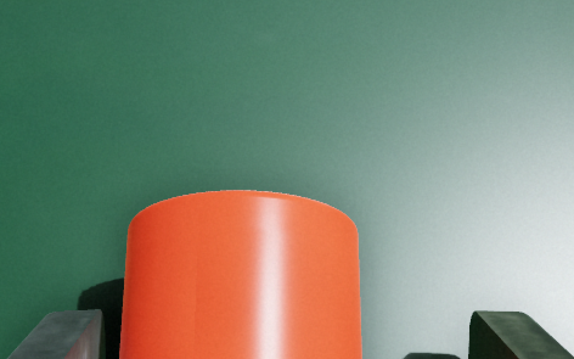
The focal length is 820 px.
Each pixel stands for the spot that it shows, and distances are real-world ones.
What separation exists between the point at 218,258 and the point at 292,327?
0.011 metres

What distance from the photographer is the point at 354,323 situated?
96mm

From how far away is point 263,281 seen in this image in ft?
0.291

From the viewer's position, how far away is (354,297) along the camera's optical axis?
97 millimetres

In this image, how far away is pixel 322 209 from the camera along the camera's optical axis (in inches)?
3.76

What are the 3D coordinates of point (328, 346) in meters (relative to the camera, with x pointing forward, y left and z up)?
(0.090, -0.005, -0.018)

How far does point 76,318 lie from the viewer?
9.8 cm

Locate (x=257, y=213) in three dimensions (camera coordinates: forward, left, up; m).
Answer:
(0.092, 0.003, -0.004)

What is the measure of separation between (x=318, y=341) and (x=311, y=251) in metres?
0.010

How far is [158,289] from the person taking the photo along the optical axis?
0.091 meters

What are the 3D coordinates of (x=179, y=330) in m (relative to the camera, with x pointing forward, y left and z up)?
(0.088, 0.012, -0.016)

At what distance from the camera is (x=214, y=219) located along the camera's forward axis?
9.1 cm

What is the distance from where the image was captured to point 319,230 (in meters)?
0.094

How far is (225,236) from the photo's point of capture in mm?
90
